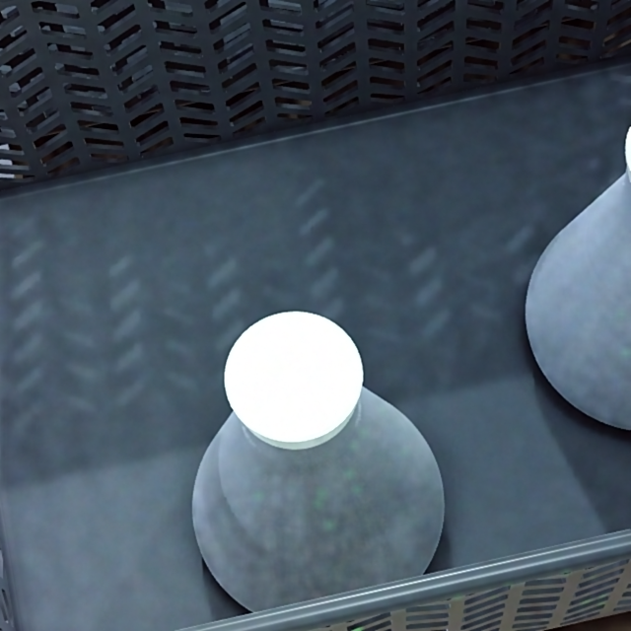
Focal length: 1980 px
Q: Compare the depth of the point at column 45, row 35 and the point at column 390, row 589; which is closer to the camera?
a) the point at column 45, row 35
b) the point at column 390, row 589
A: b
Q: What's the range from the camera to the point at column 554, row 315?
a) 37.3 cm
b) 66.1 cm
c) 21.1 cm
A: b
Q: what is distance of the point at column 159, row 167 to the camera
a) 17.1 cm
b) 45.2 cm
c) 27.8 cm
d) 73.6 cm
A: d
